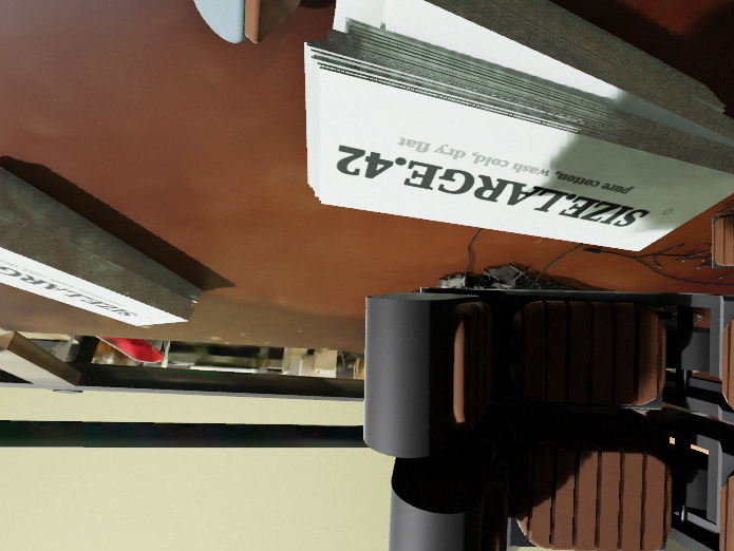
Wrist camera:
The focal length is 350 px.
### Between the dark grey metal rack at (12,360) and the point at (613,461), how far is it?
approx. 49.8 centimetres

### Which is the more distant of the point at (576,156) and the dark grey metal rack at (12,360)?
the dark grey metal rack at (12,360)

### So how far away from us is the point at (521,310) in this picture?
approx. 6.2 centimetres

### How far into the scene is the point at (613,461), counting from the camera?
approx. 5.7 centimetres

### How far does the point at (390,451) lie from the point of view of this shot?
approx. 4.3 centimetres

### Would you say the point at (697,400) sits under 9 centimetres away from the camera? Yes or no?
yes

